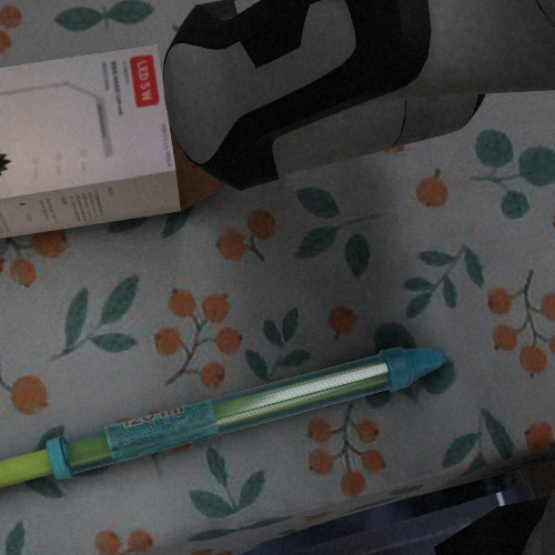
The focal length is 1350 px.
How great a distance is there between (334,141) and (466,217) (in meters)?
0.36

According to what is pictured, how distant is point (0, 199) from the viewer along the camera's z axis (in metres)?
0.97

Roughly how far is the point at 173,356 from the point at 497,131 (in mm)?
315

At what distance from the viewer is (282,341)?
103.4 centimetres

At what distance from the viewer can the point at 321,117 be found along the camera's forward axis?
630 mm

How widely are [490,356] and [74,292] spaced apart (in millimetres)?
322

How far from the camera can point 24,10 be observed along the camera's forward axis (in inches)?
43.54

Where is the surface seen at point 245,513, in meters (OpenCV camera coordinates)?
(-0.024, 0.175, 0.997)

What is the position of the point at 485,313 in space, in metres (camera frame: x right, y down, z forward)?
(0.161, 0.028, 1.045)

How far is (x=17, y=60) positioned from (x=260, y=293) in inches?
10.74

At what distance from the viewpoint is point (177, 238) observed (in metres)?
1.05

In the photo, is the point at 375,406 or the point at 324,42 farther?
the point at 375,406

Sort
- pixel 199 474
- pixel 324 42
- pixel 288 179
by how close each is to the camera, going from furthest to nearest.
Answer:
pixel 288 179, pixel 199 474, pixel 324 42

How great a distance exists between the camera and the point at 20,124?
0.99 metres

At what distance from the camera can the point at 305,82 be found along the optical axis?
2.015 ft

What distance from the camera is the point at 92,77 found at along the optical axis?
39.33 inches

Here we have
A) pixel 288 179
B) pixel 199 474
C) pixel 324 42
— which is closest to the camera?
pixel 324 42

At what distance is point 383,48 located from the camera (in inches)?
21.91

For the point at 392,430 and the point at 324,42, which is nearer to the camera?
the point at 324,42

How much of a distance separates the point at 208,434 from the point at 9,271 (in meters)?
0.20

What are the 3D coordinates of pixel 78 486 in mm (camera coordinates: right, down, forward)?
(-148, 155, 998)

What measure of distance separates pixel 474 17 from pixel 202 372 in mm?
539
